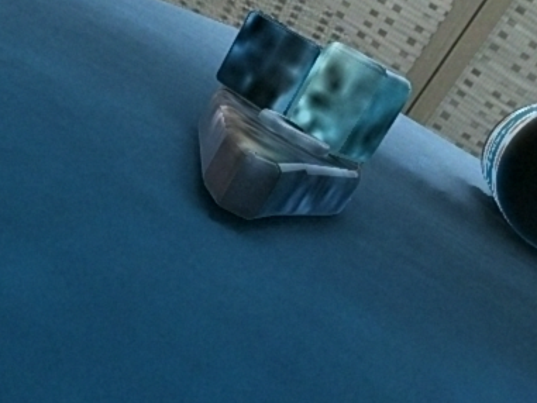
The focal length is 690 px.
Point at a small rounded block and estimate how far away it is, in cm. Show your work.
Location: (275, 78)
Endpoints: (247, 99), (288, 26)
Apparent size = √((288 - 247)² + (99 - 26)²) = 84 px
Real size ≈ 1.8 cm
Distance = focal length · real size / apparent size = 690 · 1.8 / 84 = 14.8 cm
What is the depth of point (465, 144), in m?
0.928
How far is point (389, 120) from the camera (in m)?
0.149
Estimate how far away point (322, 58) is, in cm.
14.4
